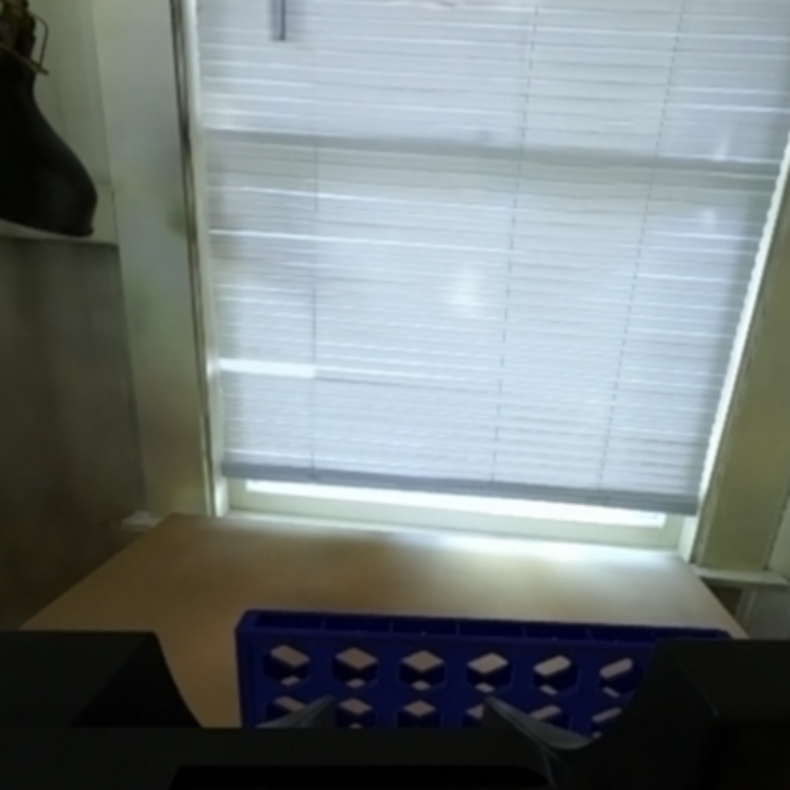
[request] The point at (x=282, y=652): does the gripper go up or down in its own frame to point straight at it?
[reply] down
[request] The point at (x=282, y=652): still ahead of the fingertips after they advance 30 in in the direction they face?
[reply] no
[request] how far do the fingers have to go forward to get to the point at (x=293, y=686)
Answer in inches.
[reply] 2.8
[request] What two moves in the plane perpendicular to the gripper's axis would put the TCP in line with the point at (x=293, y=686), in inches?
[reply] 2.5 to the left, 2.7 down
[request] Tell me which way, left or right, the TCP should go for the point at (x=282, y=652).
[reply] left
